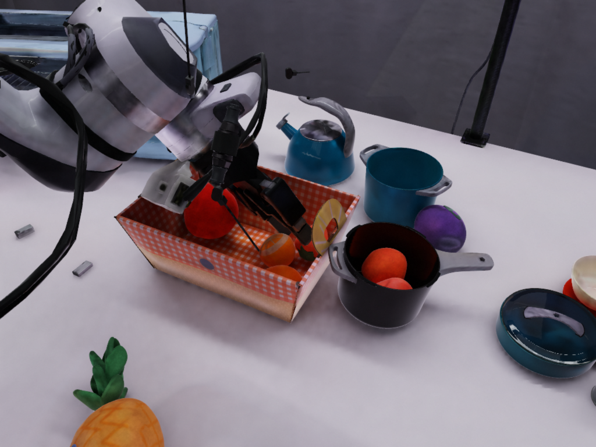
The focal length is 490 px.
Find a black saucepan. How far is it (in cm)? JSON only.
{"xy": [377, 300], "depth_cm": 55.7}
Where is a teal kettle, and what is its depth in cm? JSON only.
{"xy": [301, 152], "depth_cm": 81.9}
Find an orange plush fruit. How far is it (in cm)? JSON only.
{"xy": [132, 425], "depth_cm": 43.1}
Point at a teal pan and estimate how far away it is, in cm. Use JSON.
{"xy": [559, 370], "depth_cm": 53.8}
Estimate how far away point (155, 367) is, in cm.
56.6
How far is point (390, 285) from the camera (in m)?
0.580
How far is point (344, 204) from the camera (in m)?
0.660
